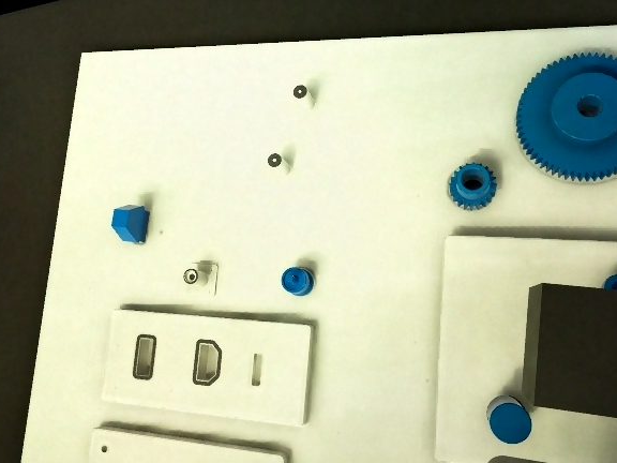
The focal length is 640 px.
Which has the lower depth value, the spot at pixel (573, 205) or the spot at pixel (300, 50)?
the spot at pixel (573, 205)
What is the distance between the small blue stepped cylinder seen at (301, 280) and the spot at pixel (262, 205), measured point to point?
5.3 centimeters
Please tell me the depth of the small blue stepped cylinder seen at (301, 280) as seen from the camera.
32.9 centimeters
